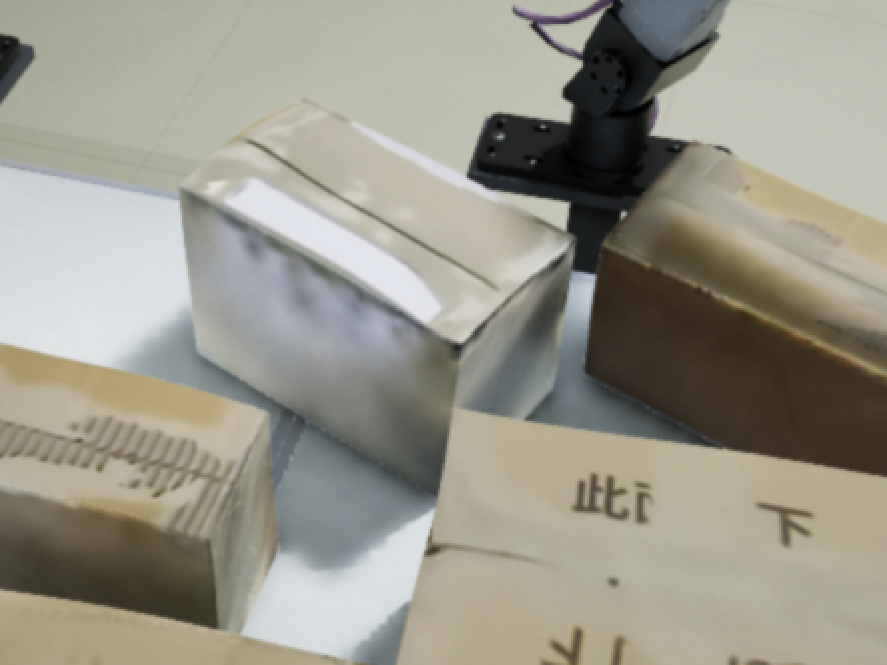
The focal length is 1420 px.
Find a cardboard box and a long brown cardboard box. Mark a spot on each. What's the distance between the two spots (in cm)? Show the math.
Cardboard box: at (431, 273), depth ≈ 85.2 cm
Long brown cardboard box: at (799, 301), depth ≈ 86.5 cm
Offset in the image plane ≈ 22.6 cm
Depth offset = 86.5 - 85.2 = 1.3 cm
Total distance = √(offset in the image plane² + depth offset²) = √(22.6² + 1.3²) = 22.6 cm
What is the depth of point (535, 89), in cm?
247.5
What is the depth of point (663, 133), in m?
2.394
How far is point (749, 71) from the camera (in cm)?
251.7
